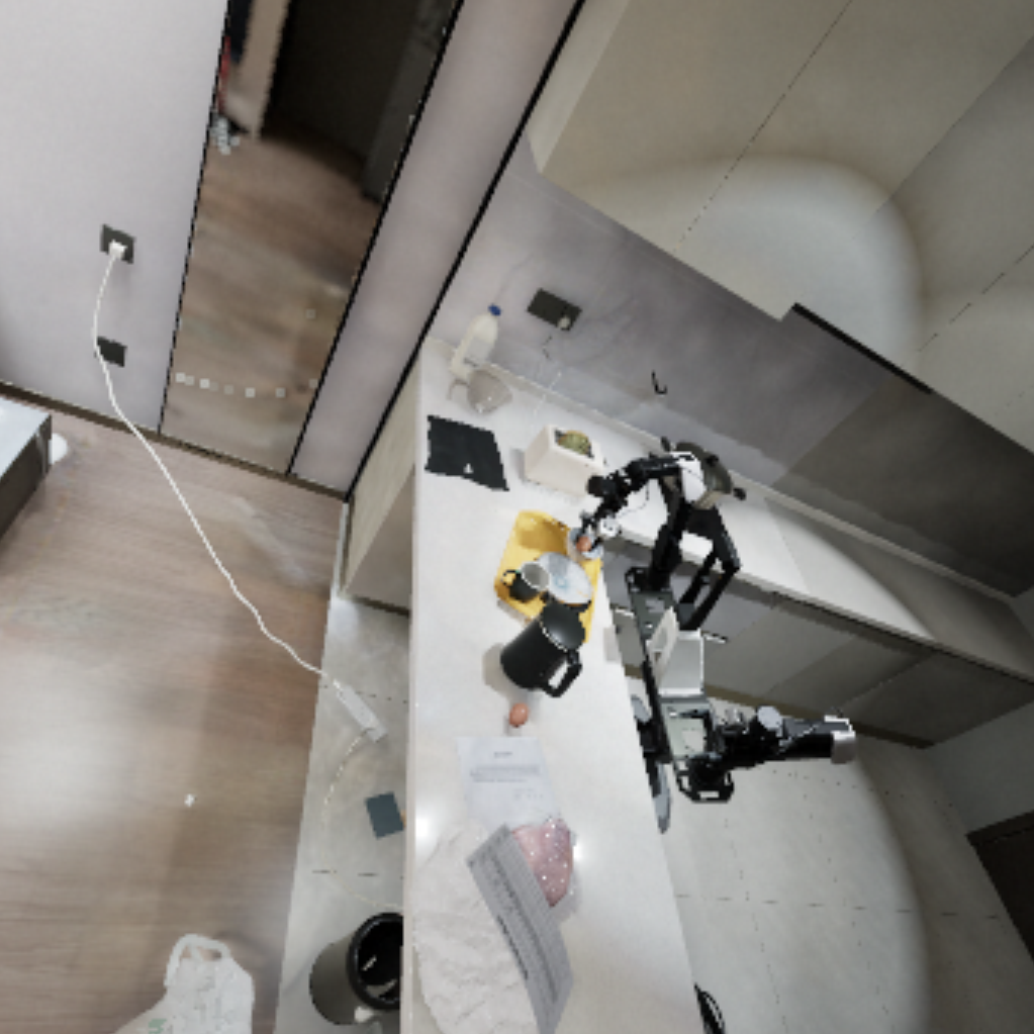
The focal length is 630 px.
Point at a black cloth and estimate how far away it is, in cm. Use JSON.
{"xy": [456, 444], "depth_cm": 194.5}
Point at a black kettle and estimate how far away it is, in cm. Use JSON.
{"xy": [538, 647], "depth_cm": 139.5}
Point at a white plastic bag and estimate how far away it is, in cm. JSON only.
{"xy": [471, 987], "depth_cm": 97.0}
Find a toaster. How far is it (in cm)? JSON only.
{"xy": [544, 450], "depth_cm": 192.8}
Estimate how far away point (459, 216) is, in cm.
192.5
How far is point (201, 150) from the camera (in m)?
1.75
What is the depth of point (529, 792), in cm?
131.5
